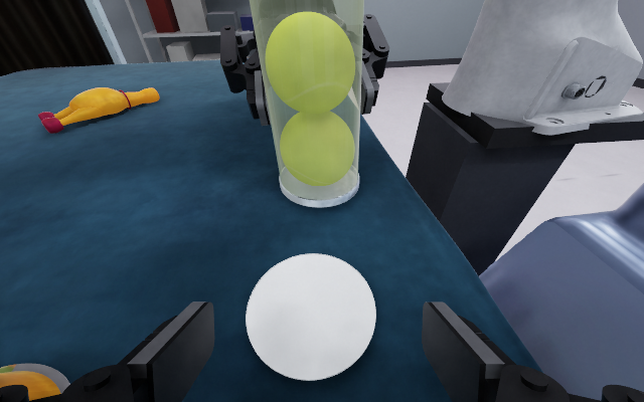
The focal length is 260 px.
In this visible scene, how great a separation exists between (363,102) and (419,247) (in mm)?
113

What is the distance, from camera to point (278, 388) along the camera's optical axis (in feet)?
0.387

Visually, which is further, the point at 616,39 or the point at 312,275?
the point at 616,39

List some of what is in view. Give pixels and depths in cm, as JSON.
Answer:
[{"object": "yellow rubber chicken", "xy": [84, 108], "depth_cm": 34.2}, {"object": "transparent canister", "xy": [315, 135], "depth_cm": 17.7}]

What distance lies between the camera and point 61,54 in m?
0.645

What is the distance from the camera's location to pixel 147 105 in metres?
0.406

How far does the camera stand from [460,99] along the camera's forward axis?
32.4cm

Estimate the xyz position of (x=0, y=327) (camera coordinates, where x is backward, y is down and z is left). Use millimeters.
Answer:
(-140, 69, 176)

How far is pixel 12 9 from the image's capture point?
0.583m

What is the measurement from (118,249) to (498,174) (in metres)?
0.414

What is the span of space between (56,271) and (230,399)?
0.488ft

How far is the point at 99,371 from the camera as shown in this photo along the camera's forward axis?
6.1 centimetres

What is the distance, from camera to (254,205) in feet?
0.712

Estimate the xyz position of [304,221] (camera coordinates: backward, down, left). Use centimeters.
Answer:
(-20.2, 1.6, 1.4)

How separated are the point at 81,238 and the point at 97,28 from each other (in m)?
0.715

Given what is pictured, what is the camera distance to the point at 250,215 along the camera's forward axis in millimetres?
207

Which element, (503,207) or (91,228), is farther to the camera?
(503,207)

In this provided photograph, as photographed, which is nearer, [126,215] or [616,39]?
[126,215]
